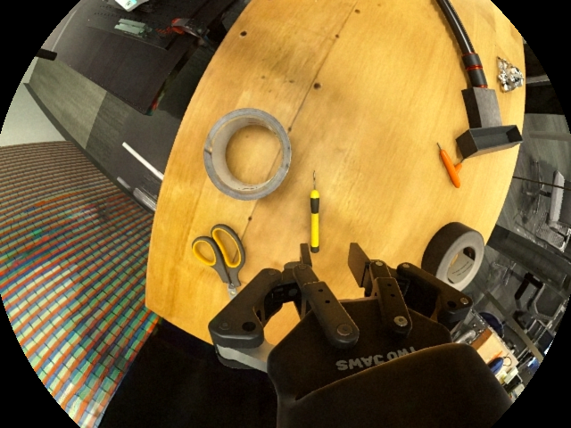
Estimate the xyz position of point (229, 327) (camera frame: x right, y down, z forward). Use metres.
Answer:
(-0.023, 0.046, 0.072)

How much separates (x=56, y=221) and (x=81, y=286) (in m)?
0.35

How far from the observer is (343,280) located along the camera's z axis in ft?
0.97

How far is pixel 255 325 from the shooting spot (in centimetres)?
7.6

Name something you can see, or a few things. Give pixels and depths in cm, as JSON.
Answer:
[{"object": "small yellow screwdriver", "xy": [316, 194], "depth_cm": 24.9}, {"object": "scissors", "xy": [219, 264], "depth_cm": 27.8}, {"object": "dark grey tape roll", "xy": [471, 260], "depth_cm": 24.7}]

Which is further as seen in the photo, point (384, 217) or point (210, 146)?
point (384, 217)

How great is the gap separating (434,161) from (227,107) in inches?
11.90

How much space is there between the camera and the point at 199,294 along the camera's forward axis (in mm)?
308

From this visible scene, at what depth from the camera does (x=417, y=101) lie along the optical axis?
21.9 centimetres

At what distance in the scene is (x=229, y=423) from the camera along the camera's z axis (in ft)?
1.03

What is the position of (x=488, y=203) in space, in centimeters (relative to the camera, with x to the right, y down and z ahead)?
(39.5, -2.0, 25.7)

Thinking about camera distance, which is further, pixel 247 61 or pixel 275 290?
pixel 247 61

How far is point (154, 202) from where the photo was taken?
41.75 inches

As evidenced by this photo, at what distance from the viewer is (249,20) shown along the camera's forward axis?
0.630 feet

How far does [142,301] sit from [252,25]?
2.702 feet

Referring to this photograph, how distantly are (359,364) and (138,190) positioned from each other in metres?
1.36

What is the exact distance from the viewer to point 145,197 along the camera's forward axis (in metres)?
1.03

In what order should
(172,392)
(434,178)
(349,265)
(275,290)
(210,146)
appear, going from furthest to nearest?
1. (172,392)
2. (434,178)
3. (210,146)
4. (349,265)
5. (275,290)
